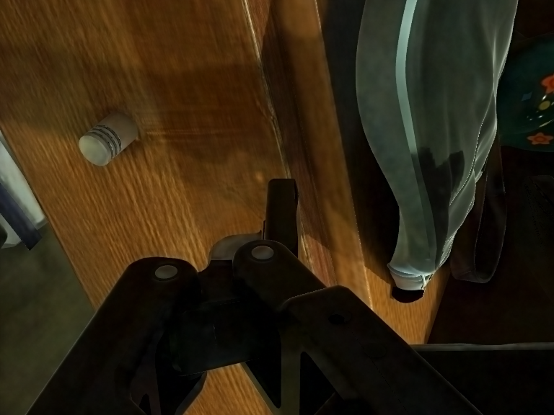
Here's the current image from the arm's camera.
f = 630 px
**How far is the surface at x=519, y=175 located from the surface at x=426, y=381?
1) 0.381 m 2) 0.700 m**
1)

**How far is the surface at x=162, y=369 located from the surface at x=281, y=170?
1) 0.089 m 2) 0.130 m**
1)

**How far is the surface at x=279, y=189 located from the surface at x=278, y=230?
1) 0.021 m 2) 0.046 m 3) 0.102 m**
1)

